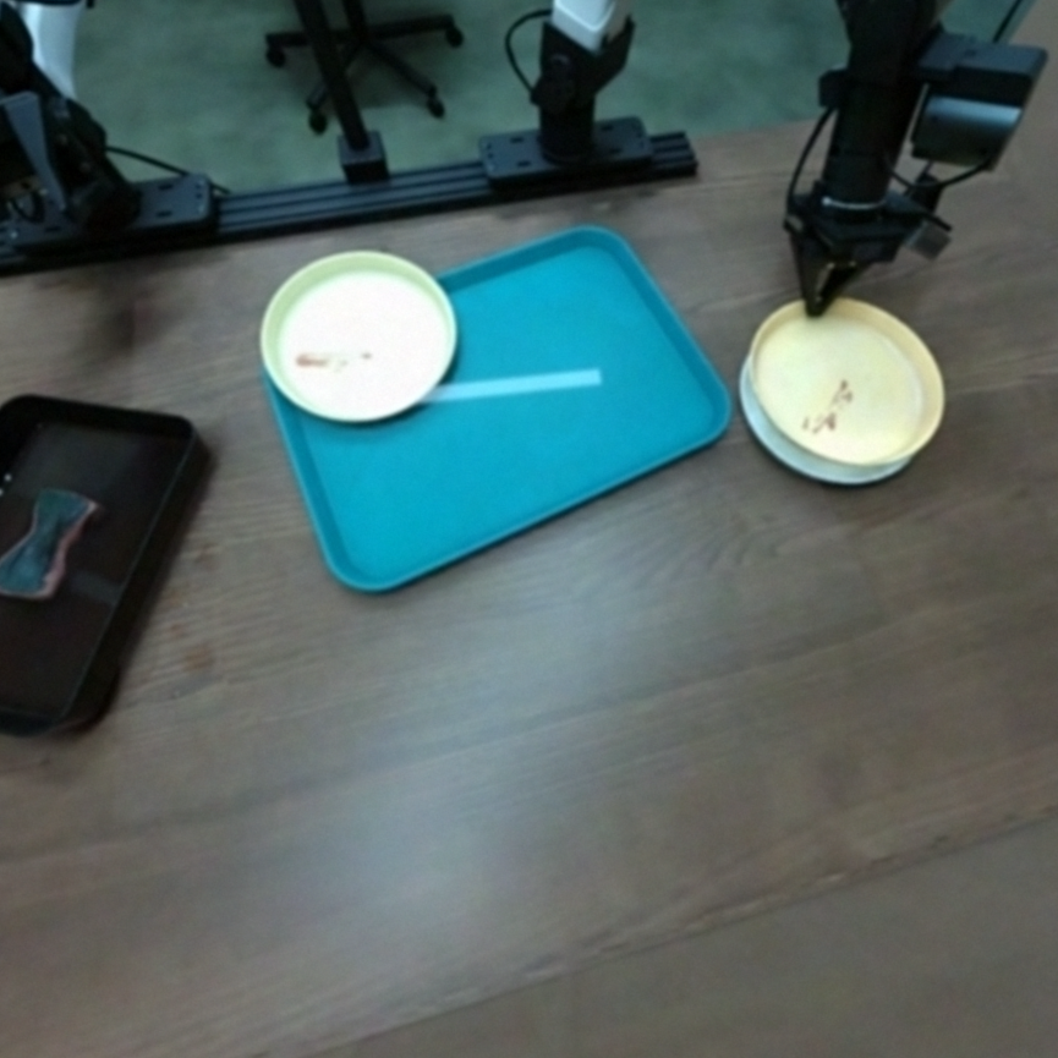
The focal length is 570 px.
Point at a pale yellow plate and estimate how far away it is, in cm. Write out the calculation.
Location: (356, 323)
Edge pixels: (262, 336), (455, 336)
Size in pixels = 455 - 262 = 193 px
Real size ≈ 18.4 cm
Distance = focal length × real size / size in pixels = 570 × 18.4 / 193 = 54.3 cm
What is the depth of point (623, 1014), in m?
0.33
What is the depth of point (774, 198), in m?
0.70
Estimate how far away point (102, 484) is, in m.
0.52
